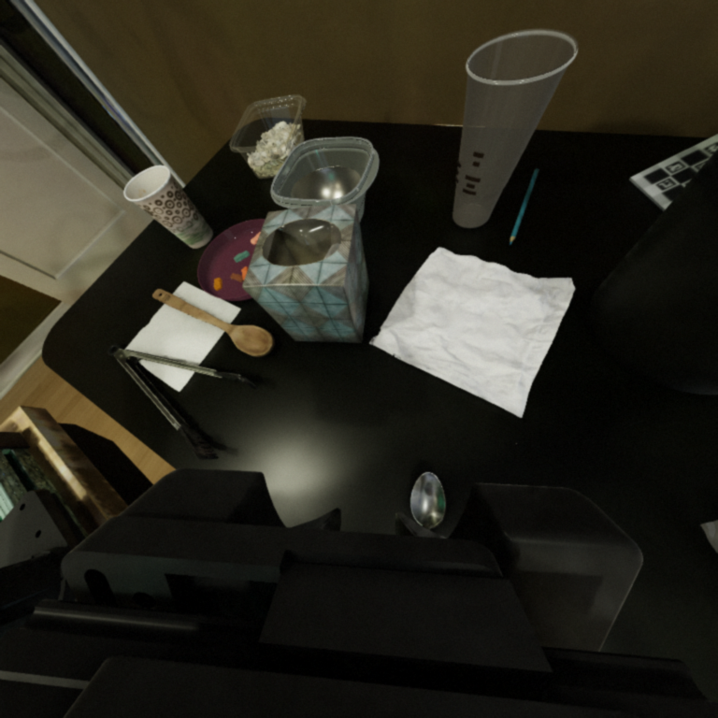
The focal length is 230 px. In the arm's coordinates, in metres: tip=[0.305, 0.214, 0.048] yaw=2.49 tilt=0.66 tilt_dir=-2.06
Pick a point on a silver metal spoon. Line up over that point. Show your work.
Silver metal spoon: pixel (427, 517)
Going straight down, the gripper lands at: (384, 483)
Error right in the image: about 0.047 m
Error up in the image: about -0.030 m
Image right, in the arm's axes = (cos(yaw), sin(yaw)) = (cos(2.49), sin(2.49)) = (-0.795, 0.606)
Image up, in the arm's axes = (-sin(yaw), cos(yaw)) = (-0.606, -0.795)
Move = error right * image right + error up * image up = 0.047 * (-0.795, 0.606) + (-0.030) * (-0.606, -0.795) = (-0.019, 0.052) m
Target = tip + move = (0.305, 0.214) + (-0.019, 0.052) = (0.286, 0.266) m
Length of the move = sqrt((-0.019)^2 + 0.052^2) = 0.055 m
Lined up before moving (within 0.02 m)? 0.055 >= 0.02, so no
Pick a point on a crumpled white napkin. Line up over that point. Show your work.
Crumpled white napkin: pixel (500, 319)
Going straight down, the gripper lands at: (384, 483)
Error right in the image: about 0.157 m
Error up in the image: about 0.206 m
Image right, in the arm's axes = (cos(yaw), sin(yaw)) = (cos(2.49), sin(2.49)) = (-0.795, 0.606)
Image up, in the arm's axes = (-sin(yaw), cos(yaw)) = (-0.606, -0.795)
Move = error right * image right + error up * image up = 0.157 * (-0.795, 0.606) + 0.206 * (-0.606, -0.795) = (-0.250, -0.069) m
Target = tip + move = (0.305, 0.214) + (-0.250, -0.069) = (0.055, 0.145) m
Length of the move = sqrt((-0.250)^2 + (-0.069)^2) = 0.259 m
Lined up before moving (within 0.02 m)? 0.259 >= 0.02, so no
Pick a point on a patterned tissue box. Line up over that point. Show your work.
Patterned tissue box: pixel (305, 276)
Going straight down, the gripper lands at: (384, 483)
Error right in the image: about -0.070 m
Error up in the image: about 0.193 m
Image right, in the arm's axes = (cos(yaw), sin(yaw)) = (cos(2.49), sin(2.49)) = (-0.795, 0.606)
Image up, in the arm's axes = (-sin(yaw), cos(yaw)) = (-0.606, -0.795)
Move = error right * image right + error up * image up = -0.070 * (-0.795, 0.606) + 0.193 * (-0.606, -0.795) = (-0.061, -0.196) m
Target = tip + move = (0.305, 0.214) + (-0.061, -0.196) = (0.244, 0.018) m
Length of the move = sqrt((-0.061)^2 + (-0.196)^2) = 0.205 m
Lined up before moving (within 0.02 m)? 0.205 >= 0.02, so no
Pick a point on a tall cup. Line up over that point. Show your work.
Tall cup: pixel (497, 91)
Going straight down, the gripper lands at: (384, 483)
Error right in the image: about 0.122 m
Error up in the image: about 0.368 m
Image right, in the arm's axes = (cos(yaw), sin(yaw)) = (cos(2.49), sin(2.49)) = (-0.795, 0.606)
Image up, in the arm's axes = (-sin(yaw), cos(yaw)) = (-0.606, -0.795)
Move = error right * image right + error up * image up = 0.122 * (-0.795, 0.606) + 0.368 * (-0.606, -0.795) = (-0.320, -0.219) m
Target = tip + move = (0.305, 0.214) + (-0.320, -0.219) = (-0.015, -0.005) m
Length of the move = sqrt((-0.320)^2 + (-0.219)^2) = 0.388 m
Lined up before moving (within 0.02 m)? 0.388 >= 0.02, so no
